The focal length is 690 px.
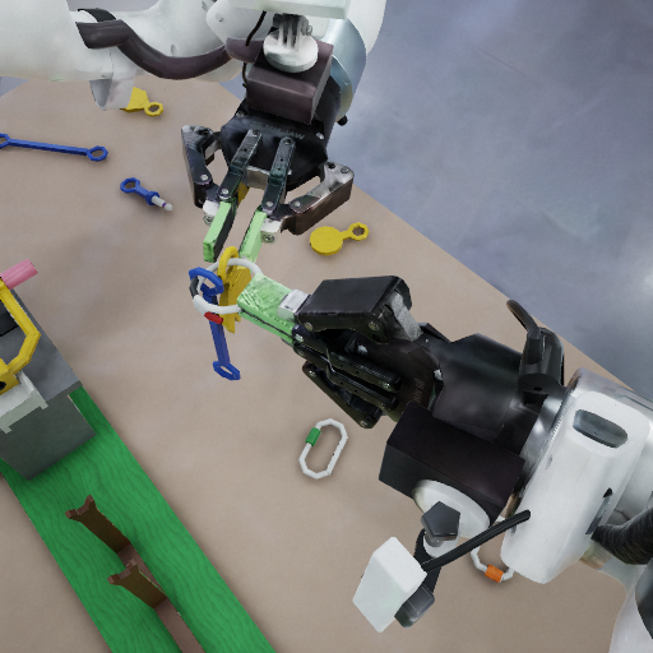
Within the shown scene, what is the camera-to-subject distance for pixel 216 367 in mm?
535

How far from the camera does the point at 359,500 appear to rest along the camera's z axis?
625 millimetres

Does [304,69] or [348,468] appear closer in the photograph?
[304,69]

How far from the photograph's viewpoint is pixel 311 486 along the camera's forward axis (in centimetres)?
63.2

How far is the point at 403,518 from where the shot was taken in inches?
24.31

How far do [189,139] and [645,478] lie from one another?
0.375 m

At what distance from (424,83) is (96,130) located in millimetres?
1531

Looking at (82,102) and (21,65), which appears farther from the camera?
(82,102)

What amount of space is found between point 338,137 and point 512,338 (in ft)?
4.821

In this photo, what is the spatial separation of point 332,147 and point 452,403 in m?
1.791

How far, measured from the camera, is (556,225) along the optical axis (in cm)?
188.9

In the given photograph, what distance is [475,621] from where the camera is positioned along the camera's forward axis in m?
0.574

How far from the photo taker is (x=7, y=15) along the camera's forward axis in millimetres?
434

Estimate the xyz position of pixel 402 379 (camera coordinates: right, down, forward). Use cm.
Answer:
(4.0, 2.8, 36.1)

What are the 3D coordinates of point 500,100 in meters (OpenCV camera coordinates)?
(0.536, -0.698, 2.137)

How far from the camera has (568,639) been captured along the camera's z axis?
22.35 inches

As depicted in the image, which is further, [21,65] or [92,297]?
[92,297]
